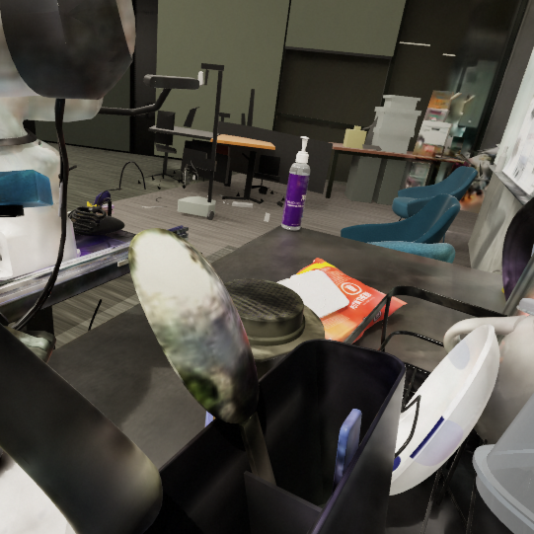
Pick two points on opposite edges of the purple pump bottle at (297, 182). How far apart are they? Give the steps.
Real span ≈ 21.3 cm
Edges: (290, 229), (305, 136)
Span in the image = √((305 - 290)² + (229 - 136)²) = 94 px
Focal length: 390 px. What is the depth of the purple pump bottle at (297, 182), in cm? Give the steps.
Depth = focal length · real span / span in the image = 390 · 21.3 / 94 = 88.4 cm
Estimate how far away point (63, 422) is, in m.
0.090
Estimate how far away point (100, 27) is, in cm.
21.5
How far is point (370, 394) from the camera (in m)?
0.210
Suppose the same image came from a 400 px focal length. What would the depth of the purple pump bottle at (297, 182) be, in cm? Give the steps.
Depth = focal length · real span / span in the image = 400 · 21.3 / 94 = 90.6 cm
